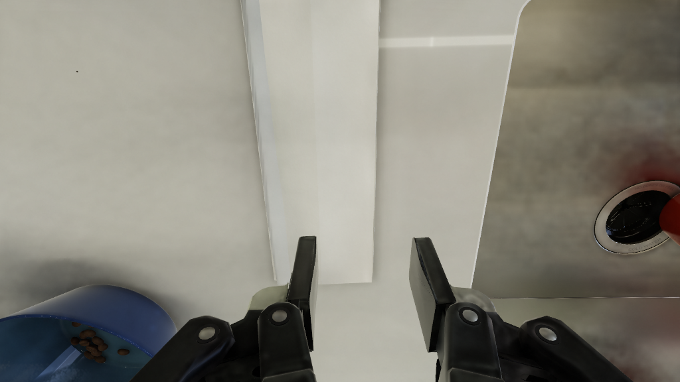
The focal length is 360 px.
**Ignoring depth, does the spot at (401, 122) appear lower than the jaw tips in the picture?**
no

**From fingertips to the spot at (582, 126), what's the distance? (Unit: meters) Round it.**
0.41 m

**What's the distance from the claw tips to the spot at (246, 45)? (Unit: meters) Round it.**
0.17 m

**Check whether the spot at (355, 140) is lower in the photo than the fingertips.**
no

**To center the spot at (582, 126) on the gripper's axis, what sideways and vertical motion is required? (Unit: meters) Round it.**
right 0.28 m and down 0.04 m

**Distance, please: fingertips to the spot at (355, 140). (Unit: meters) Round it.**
0.13 m

